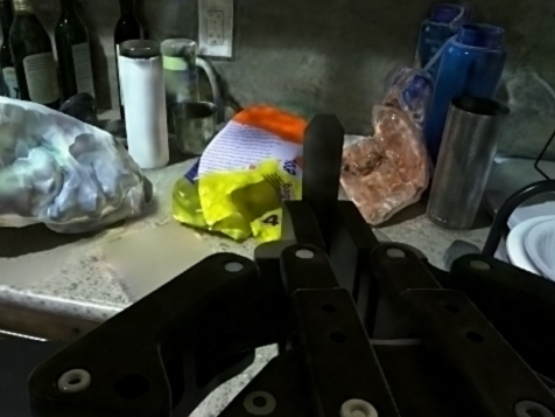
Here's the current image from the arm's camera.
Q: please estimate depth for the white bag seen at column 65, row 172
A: Approx. 67.5cm
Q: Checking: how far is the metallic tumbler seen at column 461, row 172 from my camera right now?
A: Approx. 74.7cm
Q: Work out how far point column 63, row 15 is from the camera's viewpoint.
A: Approx. 98.4cm
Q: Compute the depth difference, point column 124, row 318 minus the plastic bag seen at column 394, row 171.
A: Approx. -73.1cm
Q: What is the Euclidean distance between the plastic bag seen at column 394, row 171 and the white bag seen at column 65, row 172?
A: Approx. 50.2cm
